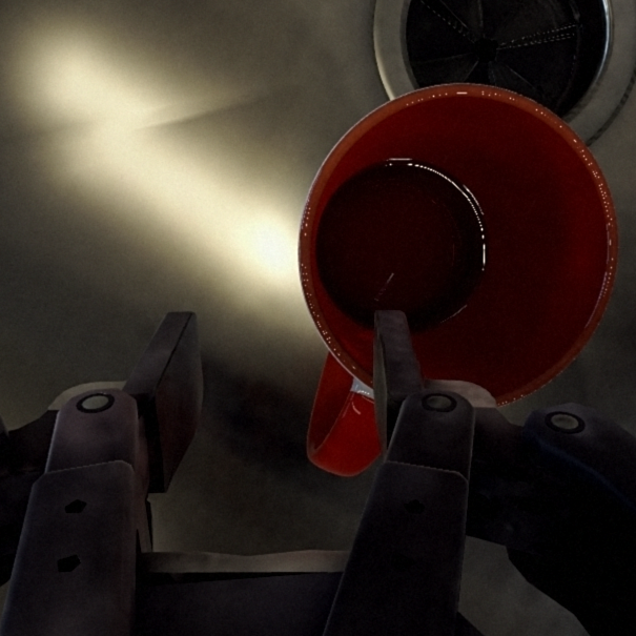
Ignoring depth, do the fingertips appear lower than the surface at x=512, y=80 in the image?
Yes

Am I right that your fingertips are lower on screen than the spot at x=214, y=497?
No

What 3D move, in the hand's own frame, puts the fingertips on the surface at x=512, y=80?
Right 94 mm, up 45 mm and forward 188 mm

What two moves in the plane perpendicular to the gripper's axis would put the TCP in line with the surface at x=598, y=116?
Right 126 mm and up 32 mm

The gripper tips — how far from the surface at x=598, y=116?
About 206 mm

